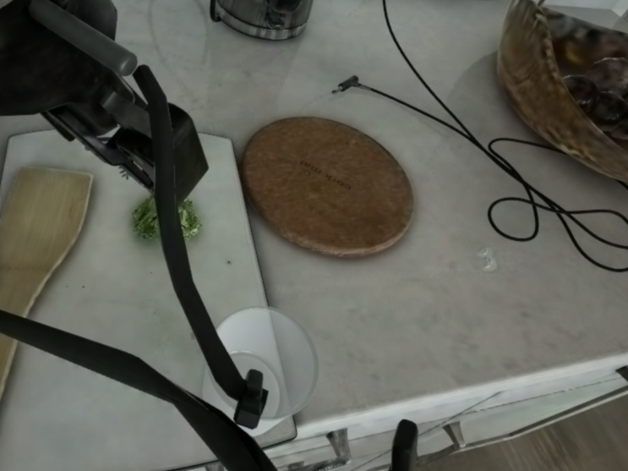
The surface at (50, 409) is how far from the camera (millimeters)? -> 292 mm
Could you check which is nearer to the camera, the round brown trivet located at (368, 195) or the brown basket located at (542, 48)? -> the round brown trivet
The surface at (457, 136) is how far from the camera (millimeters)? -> 614 mm
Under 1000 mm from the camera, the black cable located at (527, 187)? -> yes
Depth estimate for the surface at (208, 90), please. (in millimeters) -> 528 mm
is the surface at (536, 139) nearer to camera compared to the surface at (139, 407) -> no
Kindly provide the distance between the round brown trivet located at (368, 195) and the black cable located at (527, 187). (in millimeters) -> 207 mm
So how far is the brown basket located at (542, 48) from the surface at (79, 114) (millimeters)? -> 586 mm
